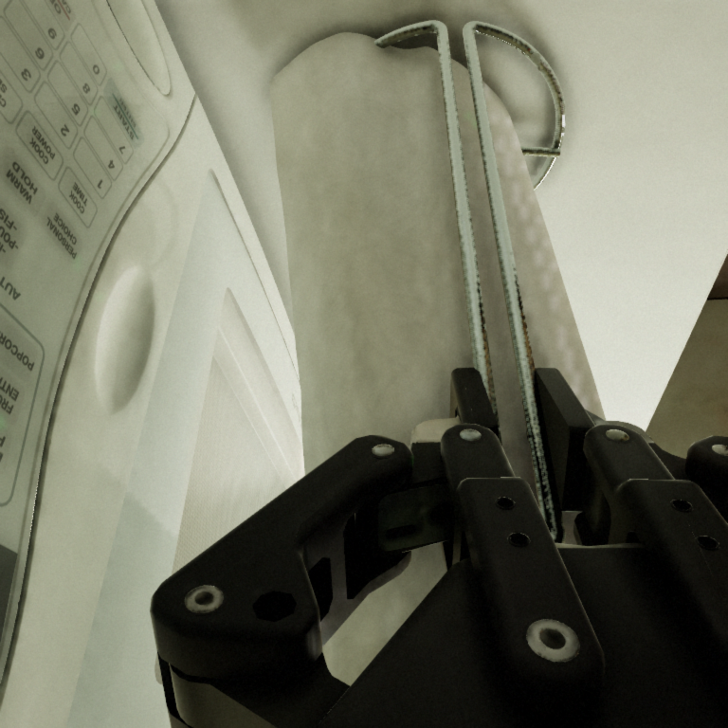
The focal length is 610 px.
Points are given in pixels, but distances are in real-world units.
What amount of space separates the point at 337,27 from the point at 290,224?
100mm

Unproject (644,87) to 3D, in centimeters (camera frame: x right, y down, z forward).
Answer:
(13.8, -13.6, 30.2)

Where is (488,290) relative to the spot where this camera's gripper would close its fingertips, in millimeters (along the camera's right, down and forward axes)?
(3, -35, 32)

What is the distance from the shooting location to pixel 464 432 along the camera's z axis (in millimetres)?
126

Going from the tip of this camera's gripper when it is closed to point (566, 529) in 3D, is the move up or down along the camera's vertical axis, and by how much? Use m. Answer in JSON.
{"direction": "down", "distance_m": 0.033}

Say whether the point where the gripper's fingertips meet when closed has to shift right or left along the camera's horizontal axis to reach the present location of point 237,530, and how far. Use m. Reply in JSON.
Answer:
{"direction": "left", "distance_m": 0.059}

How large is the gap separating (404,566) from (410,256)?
11.5 centimetres

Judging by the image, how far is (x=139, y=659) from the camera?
0.642 ft

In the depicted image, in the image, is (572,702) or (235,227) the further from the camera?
(235,227)

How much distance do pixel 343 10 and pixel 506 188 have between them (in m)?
0.115

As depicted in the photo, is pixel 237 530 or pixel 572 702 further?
pixel 237 530

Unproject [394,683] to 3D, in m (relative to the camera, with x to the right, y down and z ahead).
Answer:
(0.004, 0.039, 0.075)

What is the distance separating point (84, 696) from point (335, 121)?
0.718ft

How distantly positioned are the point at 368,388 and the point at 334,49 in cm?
17.0

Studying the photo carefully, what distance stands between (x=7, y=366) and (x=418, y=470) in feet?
0.344

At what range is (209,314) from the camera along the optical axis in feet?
0.925

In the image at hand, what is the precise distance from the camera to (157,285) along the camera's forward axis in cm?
23.0

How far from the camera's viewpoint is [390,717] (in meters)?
0.071

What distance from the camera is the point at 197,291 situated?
27.1 centimetres

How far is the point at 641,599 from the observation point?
0.283ft

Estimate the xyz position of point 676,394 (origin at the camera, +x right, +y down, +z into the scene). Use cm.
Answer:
(65.5, 6.5, 128.5)

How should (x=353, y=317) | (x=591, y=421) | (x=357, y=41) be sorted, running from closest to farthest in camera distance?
(x=591, y=421) < (x=353, y=317) < (x=357, y=41)

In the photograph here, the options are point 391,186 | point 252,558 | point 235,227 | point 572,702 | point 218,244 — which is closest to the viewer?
point 572,702

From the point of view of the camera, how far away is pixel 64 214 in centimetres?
18.1

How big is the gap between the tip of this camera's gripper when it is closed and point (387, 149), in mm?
122

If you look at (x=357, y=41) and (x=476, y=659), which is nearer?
(x=476, y=659)

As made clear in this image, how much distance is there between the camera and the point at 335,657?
168mm
